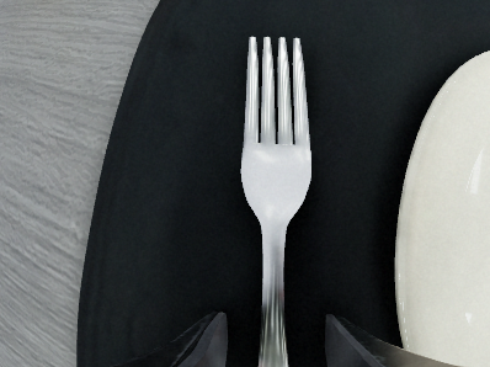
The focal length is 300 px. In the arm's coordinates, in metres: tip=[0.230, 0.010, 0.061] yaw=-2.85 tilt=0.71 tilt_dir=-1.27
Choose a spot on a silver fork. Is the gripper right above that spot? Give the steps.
Silver fork: at (270, 161)
Going straight down, the gripper lands at: (277, 303)
Offset right in the image ≈ -0.003 m
Offset up in the image ≈ 0.057 m
Image right, in the arm's axes = (cos(yaw), sin(yaw)) = (cos(-2.85), sin(-2.85)) = (-0.958, -0.287)
Image up, in the arm's axes = (-sin(yaw), cos(yaw)) = (0.287, -0.958)
Move = offset right × image right + offset up × image up = -0.003 × (-0.958, -0.287) + 0.057 × (0.287, -0.958) = (0.019, -0.054) m
Target = tip + move = (0.230, 0.010) + (0.019, -0.054) = (0.249, -0.044) m
Distance to move = √(0.019² + (-0.054)²) = 0.057 m
Lined up (within 0.02 m)? 0.057 ≥ 0.02, so no
